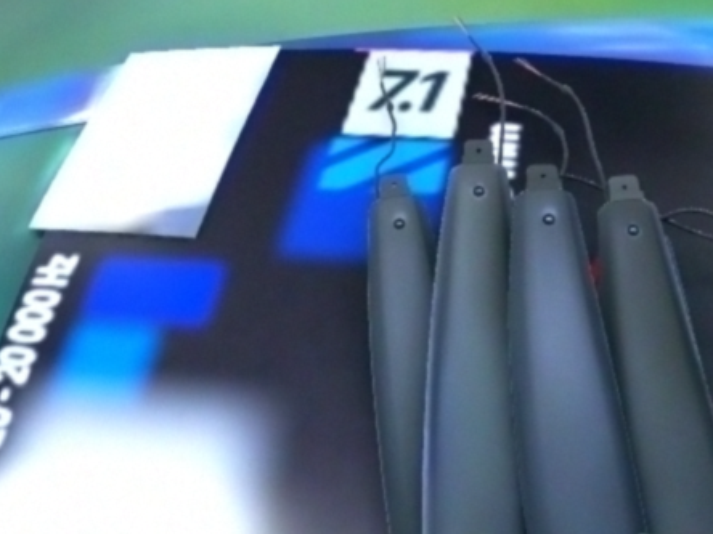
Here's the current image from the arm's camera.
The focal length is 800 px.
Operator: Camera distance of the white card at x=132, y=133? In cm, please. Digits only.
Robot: 47
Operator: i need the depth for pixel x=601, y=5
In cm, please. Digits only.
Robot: 49
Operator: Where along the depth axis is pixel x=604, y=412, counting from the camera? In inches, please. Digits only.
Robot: 11
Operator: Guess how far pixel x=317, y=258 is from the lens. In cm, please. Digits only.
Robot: 39
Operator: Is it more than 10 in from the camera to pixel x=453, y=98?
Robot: yes
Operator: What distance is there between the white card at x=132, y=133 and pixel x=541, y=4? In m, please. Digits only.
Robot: 0.27
